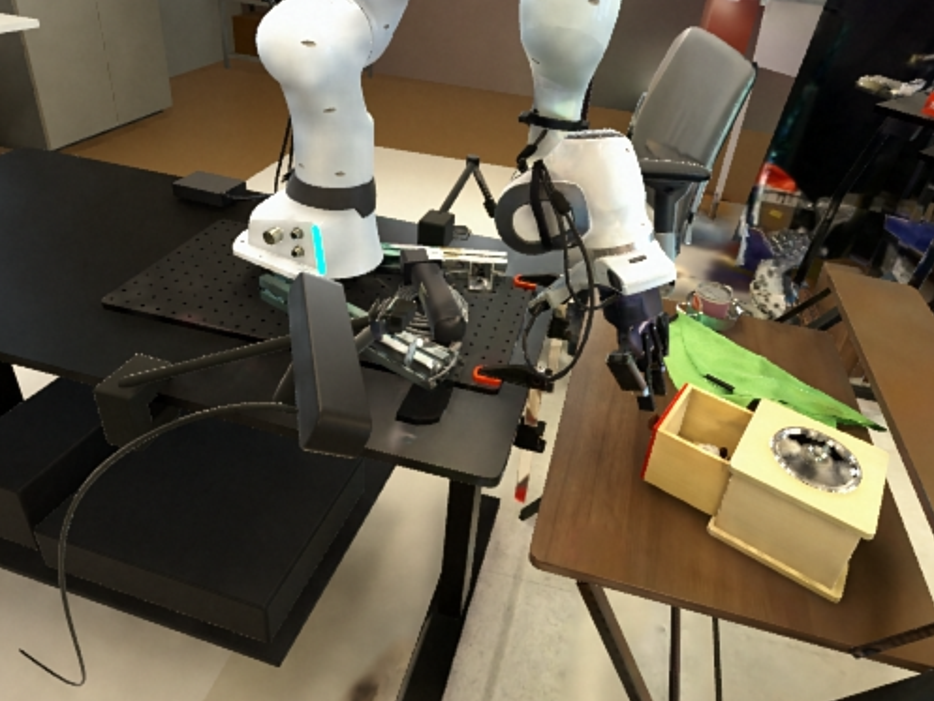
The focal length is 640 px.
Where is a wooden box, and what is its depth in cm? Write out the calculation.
Position in the image: (784, 523)
Edges: (727, 544), (794, 411)
Apparent span = √((794 - 727)² + (544 - 411)²) = 149 px
Physical span ≈ 18.1 cm
Distance from the camera = focal length × physical span / apparent span = 640 × 18.1 / 149 = 77.7 cm
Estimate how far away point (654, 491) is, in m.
0.811
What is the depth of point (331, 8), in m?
0.761
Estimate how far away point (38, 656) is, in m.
1.232
